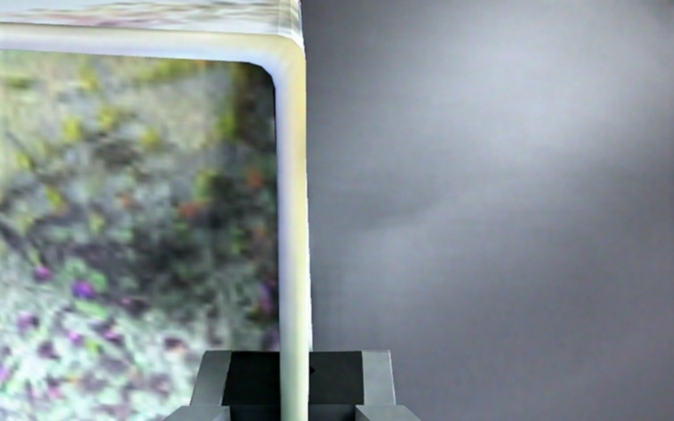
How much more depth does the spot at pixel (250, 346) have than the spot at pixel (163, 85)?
21 mm, approximately.
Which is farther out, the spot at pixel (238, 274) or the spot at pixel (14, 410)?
The spot at pixel (14, 410) is further.
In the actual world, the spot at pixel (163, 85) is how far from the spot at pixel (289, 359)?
Roughly 53 mm in a straight line.
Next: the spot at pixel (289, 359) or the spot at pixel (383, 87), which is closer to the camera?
The spot at pixel (289, 359), by the look of it.
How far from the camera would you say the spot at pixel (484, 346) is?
Maybe 192 mm.
